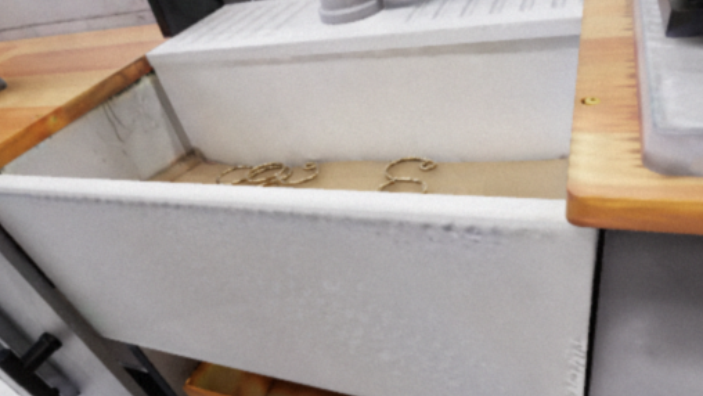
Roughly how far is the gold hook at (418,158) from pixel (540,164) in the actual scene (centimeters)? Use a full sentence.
The distance separating the gold hook at (418,158) and pixel (540,164) is roughly 8.7 centimetres.
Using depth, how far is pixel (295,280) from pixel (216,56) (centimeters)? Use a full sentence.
Pixel (295,280) and pixel (216,56) sit about 21.5 centimetres from each other.
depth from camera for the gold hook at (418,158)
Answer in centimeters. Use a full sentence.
Judging by eye, the gold hook at (418,158) is 36.5 centimetres from the camera.
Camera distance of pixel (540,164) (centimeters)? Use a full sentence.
The camera sees pixel (540,164) at a depth of 32.5 centimetres.
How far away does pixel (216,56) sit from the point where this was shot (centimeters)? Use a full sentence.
From the viewpoint of this photo, pixel (216,56) is 37.9 centimetres away.
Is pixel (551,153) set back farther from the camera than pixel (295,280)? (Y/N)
Y.
